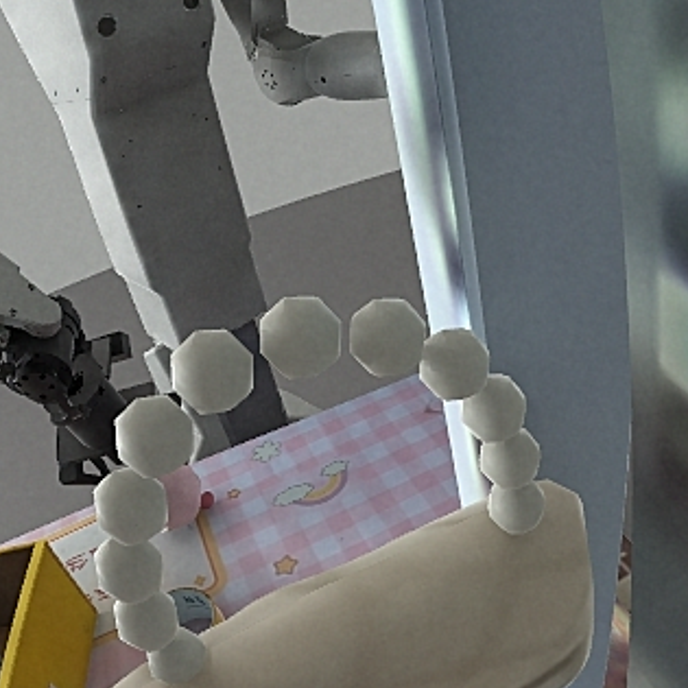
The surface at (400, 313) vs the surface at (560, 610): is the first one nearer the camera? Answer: yep
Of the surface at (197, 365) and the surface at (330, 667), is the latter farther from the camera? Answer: yep
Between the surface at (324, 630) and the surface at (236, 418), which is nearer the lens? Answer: the surface at (324, 630)
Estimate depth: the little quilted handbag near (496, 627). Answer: 11.8 cm
